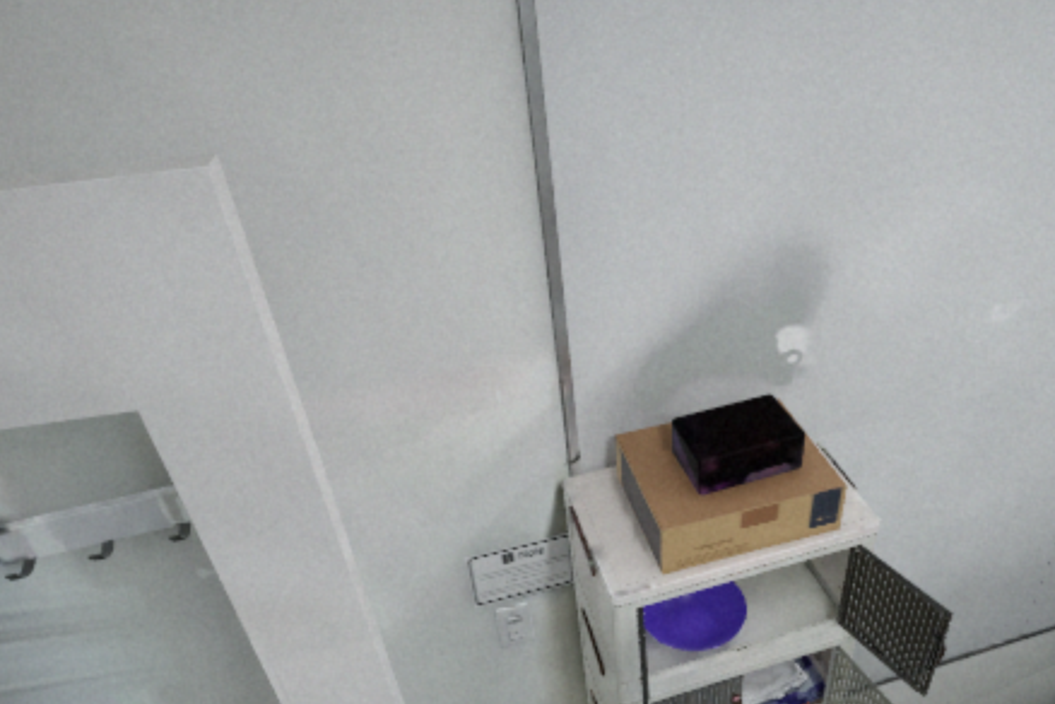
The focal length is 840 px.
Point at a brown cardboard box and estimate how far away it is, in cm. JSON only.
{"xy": [690, 517], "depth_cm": 128.6}
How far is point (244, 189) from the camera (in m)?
1.105
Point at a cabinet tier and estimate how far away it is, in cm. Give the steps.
Pixel: (863, 594)
Endpoints: (595, 638), (878, 557)
Span in the image = sqrt((878 - 595)^2 + (638 - 557)^2) = 294 px
Real span: about 50.1 cm
Depth = focal length * real span / span in the image = 840 * 50.1 / 294 = 143.1 cm
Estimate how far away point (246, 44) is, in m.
1.011
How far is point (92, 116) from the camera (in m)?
1.008
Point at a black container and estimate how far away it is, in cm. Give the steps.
Pixel: (723, 459)
Endpoints: (676, 459), (799, 428)
Span in the image = sqrt((799 - 676)^2 + (459 - 428)^2) = 127 px
Real span: about 19.9 cm
Depth = focal length * real span / span in the image = 840 * 19.9 / 127 = 131.6 cm
